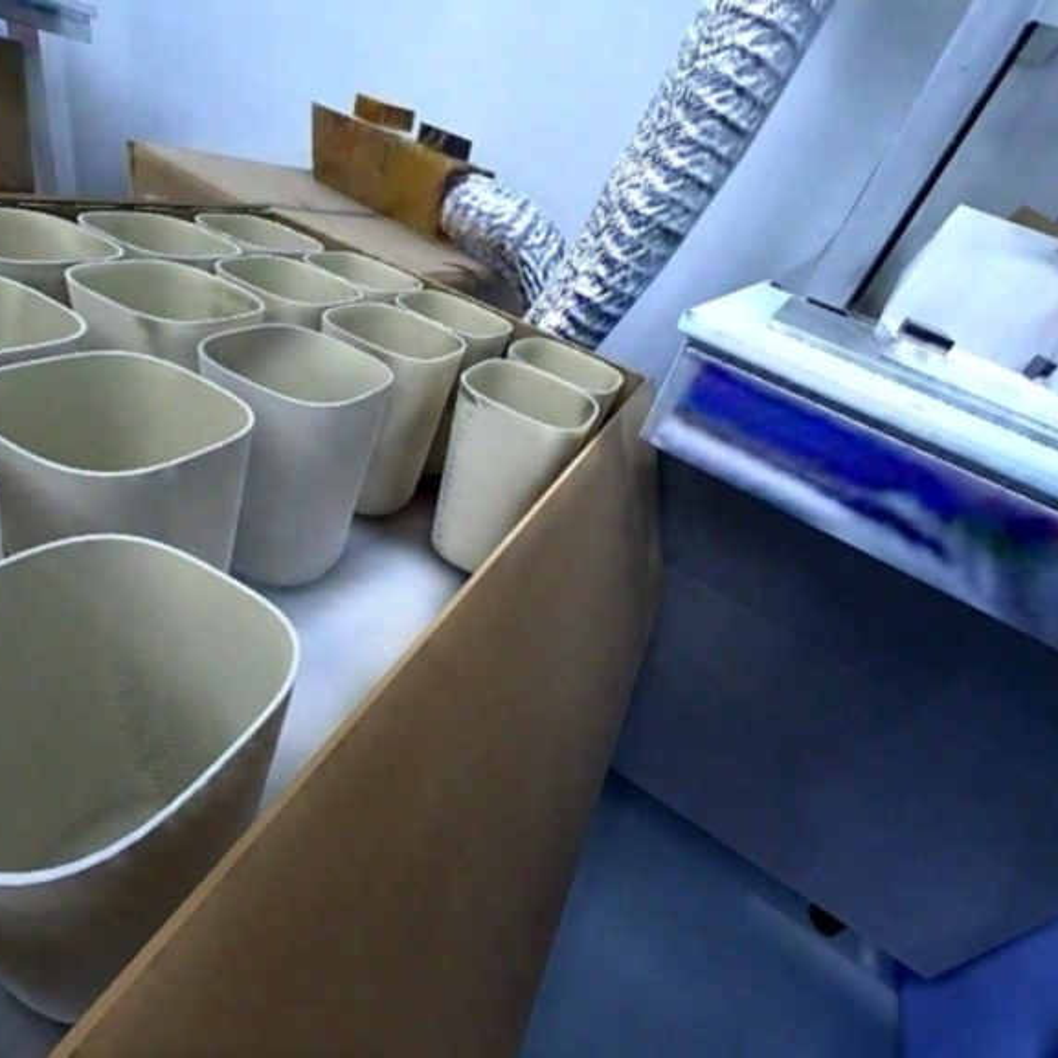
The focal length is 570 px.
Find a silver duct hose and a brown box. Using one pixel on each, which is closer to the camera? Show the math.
Silver duct hose: pixel (636, 232), depth ≈ 67.4 cm
Brown box: pixel (357, 151), depth ≈ 99.3 cm
Comparison: 67.4 < 99.3
Closer to the camera: silver duct hose
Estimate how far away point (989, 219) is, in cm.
51.4
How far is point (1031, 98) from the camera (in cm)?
70.0
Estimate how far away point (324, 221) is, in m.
0.850
